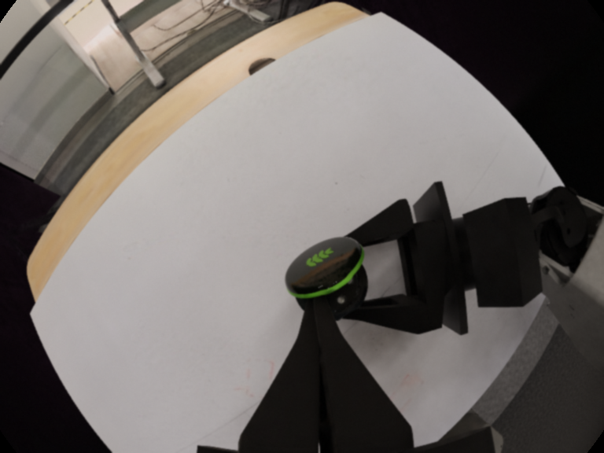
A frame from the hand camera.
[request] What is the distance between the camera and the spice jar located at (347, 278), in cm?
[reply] Approx. 9.8 cm
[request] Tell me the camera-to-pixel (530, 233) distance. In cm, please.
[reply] Approx. 7.4 cm
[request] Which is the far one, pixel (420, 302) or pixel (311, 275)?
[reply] Pixel (420, 302)
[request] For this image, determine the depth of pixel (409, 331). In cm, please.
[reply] Approx. 13.9 cm
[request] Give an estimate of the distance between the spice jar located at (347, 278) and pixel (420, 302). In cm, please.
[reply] Approx. 8.0 cm
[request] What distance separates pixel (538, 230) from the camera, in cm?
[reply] Approx. 12.1 cm
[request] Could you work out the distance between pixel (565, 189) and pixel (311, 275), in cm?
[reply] Approx. 22.0 cm
